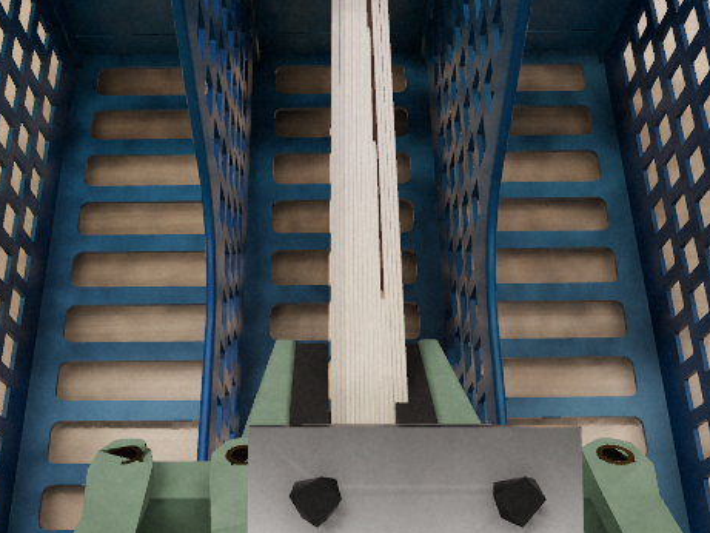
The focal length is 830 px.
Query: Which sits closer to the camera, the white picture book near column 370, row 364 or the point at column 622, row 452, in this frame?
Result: point at column 622, row 452
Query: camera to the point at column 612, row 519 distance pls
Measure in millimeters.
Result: 123
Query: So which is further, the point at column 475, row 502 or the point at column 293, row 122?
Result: point at column 293, row 122
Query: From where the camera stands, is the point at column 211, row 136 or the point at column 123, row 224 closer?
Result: point at column 211, row 136
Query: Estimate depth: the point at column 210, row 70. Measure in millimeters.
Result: 243
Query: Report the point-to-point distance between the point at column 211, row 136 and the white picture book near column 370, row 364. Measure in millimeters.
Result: 106
